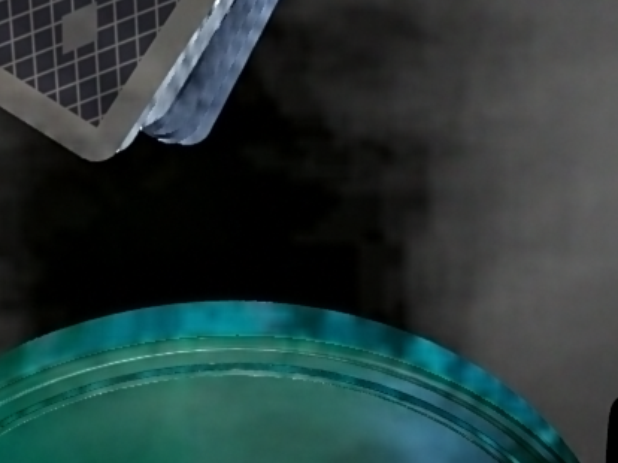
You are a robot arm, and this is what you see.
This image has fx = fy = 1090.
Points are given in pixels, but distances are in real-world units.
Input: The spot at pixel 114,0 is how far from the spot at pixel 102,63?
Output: 8 mm
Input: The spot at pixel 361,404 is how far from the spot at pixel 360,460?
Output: 6 mm
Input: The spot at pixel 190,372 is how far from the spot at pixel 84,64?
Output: 52 mm
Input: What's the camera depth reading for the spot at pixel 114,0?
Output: 132 mm
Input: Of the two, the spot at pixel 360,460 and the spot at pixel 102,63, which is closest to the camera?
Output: the spot at pixel 360,460
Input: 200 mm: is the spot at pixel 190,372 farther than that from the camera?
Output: no
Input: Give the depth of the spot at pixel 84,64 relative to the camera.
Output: 135 mm
